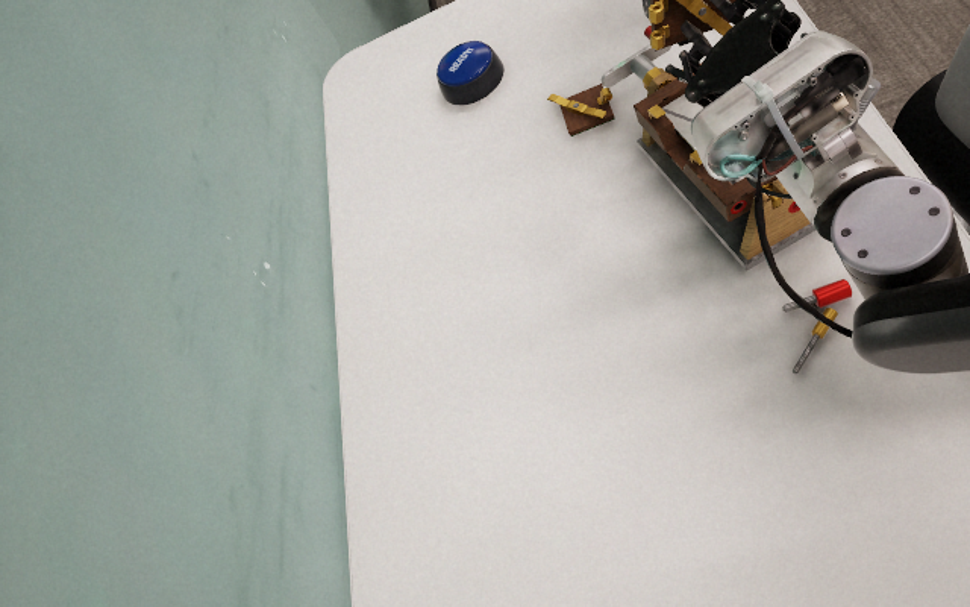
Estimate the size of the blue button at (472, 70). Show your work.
True size ≈ 8.4 cm
Edges: (439, 87), (499, 57)
Size in the image = √((499 - 439)² + (87 - 57)²) = 67 px
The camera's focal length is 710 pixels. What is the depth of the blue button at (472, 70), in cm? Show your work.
Distance = focal length · true size / size in the image = 710 · 8.4 / 67 = 89.0 cm
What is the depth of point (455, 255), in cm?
79.5
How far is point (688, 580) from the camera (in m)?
0.544
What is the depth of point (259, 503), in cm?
57.0
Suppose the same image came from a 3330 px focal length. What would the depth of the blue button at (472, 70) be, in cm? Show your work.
Distance = focal length · true size / size in the image = 3330 · 8.4 / 67 = 417.5 cm
